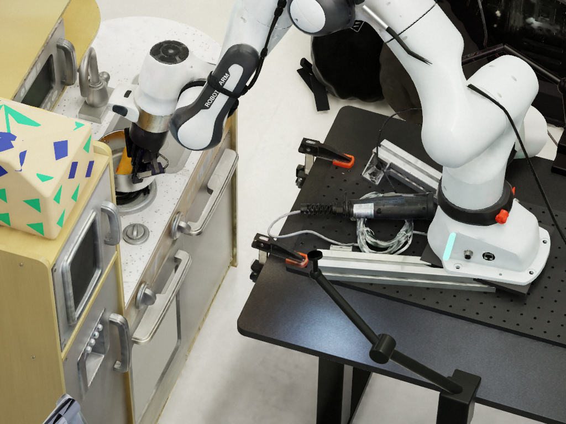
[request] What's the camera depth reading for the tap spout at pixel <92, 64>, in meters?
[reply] 4.14 m
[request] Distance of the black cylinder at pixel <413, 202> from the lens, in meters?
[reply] 3.81 m
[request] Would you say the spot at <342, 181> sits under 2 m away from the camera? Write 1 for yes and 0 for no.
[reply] 0
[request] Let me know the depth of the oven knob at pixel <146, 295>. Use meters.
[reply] 3.97 m
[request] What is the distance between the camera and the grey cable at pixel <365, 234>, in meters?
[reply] 3.79 m
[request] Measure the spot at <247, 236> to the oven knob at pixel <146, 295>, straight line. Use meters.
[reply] 0.82 m
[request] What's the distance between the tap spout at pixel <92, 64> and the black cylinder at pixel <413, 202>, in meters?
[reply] 0.77 m
